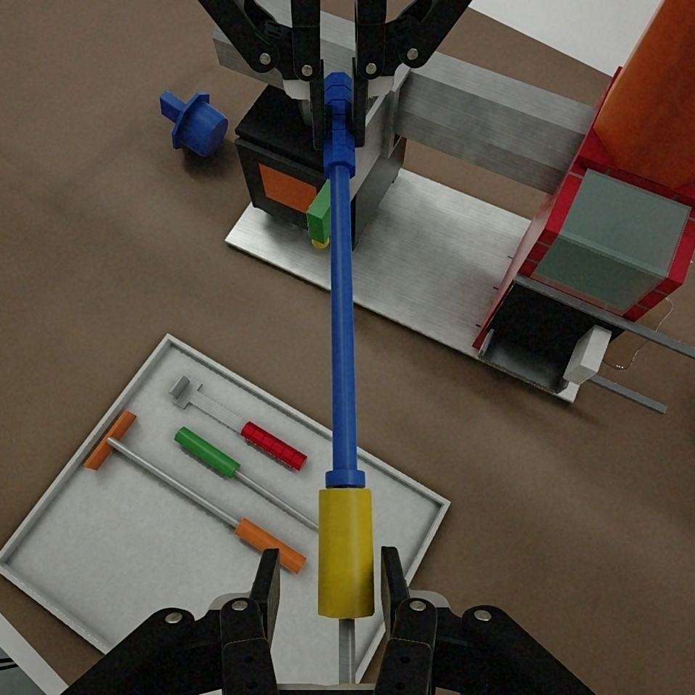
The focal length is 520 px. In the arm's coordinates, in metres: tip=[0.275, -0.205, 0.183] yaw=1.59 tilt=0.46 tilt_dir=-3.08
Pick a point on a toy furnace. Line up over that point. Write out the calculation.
Toy furnace: pixel (635, 176)
Going straight down, the gripper lands at: (339, 558)
Error right in the picture ≈ 0.177 m
Error up in the picture ≈ 0.210 m
Picture right, in the arm's axes = (cos(yaw), sin(yaw)) = (cos(1.59), sin(1.59)) = (-0.019, 1.000)
Picture up, in the arm's axes = (-sin(yaw), cos(yaw)) = (-1.000, -0.019)
Move = error right × picture right + error up × picture up = 0.177 × (-0.019, 1.000) + 0.210 × (-1.000, -0.019) = (-0.213, 0.173) m
New position = tip + move = (0.275, -0.205) + (-0.213, 0.173) = (0.062, -0.032) m
Distance to move = √((-0.213)² + 0.173²) = 0.274 m
Already lined up (within 0.02 m)? 0.274 ≥ 0.02, so no
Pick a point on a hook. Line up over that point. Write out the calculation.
Hook: pixel (224, 464)
Going straight down, the gripper lands at: (339, 558)
Error right in the picture ≈ -0.096 m
Error up in the picture ≈ 0.073 m
Picture right, in the arm's axes = (cos(yaw), sin(yaw)) = (cos(1.59), sin(1.59)) = (-0.019, 1.000)
Picture up, in the arm's axes = (-sin(yaw), cos(yaw)) = (-1.000, -0.019)
Move = error right × picture right + error up × picture up = -0.096 × (-0.019, 1.000) + 0.073 × (-1.000, -0.019) = (-0.071, -0.097) m
New position = tip + move = (0.275, -0.205) + (-0.071, -0.097) = (0.204, -0.302) m
Distance to move = √((-0.071)² + (-0.097)²) = 0.120 m
Already lined up (within 0.02 m)? 0.120 ≥ 0.02, so no
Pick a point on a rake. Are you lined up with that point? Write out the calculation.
Rake: pixel (259, 538)
Going straight down, the gripper lands at: (339, 558)
Error right in the picture ≈ -0.064 m
Error up in the picture ≈ 0.015 m
Picture right, in the arm's axes = (cos(yaw), sin(yaw)) = (cos(1.59), sin(1.59)) = (-0.019, 1.000)
Picture up, in the arm's axes = (-sin(yaw), cos(yaw)) = (-1.000, -0.019)
Move = error right × picture right + error up × picture up = -0.064 × (-0.019, 1.000) + 0.015 × (-1.000, -0.019) = (-0.014, -0.064) m
New position = tip + move = (0.275, -0.205) + (-0.014, -0.064) = (0.261, -0.269) m
Distance to move = √((-0.014)² + (-0.064)²) = 0.066 m
Lined up (within 0.02 m)? 0.066 ≥ 0.02, so no
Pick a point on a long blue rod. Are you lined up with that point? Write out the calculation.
Long blue rod: pixel (337, 174)
Going straight down, the gripper lands at: (339, 558)
Error right in the picture ≈ 0.003 m
Error up in the picture ≈ 0.179 m
Picture right, in the arm's axes = (cos(yaw), sin(yaw)) = (cos(1.59), sin(1.59)) = (-0.019, 1.000)
Picture up, in the arm's axes = (-sin(yaw), cos(yaw)) = (-1.000, -0.019)
Move = error right × picture right + error up × picture up = 0.003 × (-0.019, 1.000) + 0.179 × (-1.000, -0.019) = (-0.179, 0.000) m
New position = tip + move = (0.275, -0.205) + (-0.179, 0.000) = (0.096, -0.205) m
Distance to move = √((-0.179)² + 0.000²) = 0.179 m
Lined up (within 0.02 m)? 0.179 ≥ 0.02, so no
